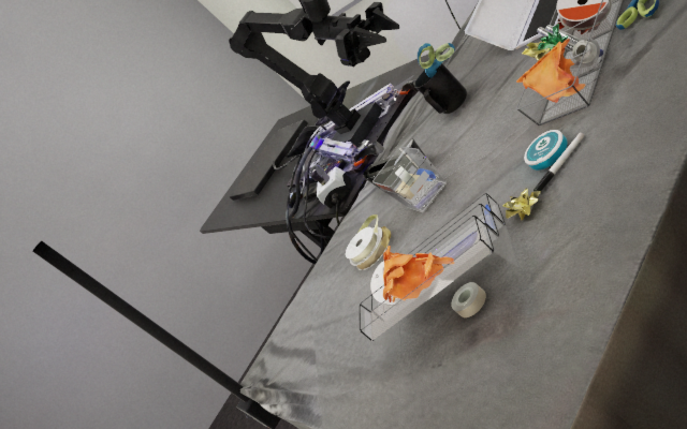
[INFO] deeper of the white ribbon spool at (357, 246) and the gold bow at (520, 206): The white ribbon spool
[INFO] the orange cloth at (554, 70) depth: 1276 millimeters
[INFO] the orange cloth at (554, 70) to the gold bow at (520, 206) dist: 292 millimeters
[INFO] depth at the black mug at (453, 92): 1625 millimeters
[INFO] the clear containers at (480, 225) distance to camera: 1070 millimeters
